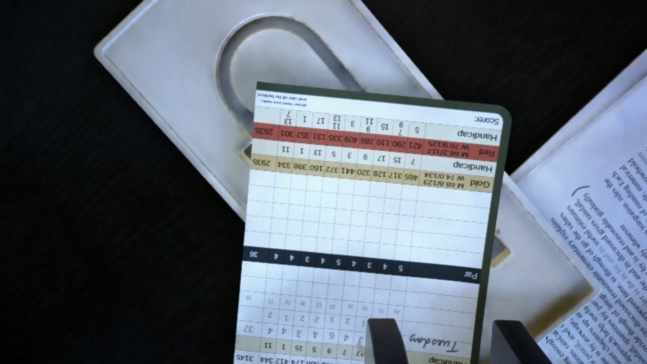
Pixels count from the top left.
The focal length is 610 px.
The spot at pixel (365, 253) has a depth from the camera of 24.5 cm.
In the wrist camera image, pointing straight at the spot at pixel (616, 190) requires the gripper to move up.
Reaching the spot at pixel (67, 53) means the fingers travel 14.0 cm to the left, 8.3 cm up and 10.6 cm forward.
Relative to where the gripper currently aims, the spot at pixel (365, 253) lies 1.5 cm to the left and 0.4 cm up.
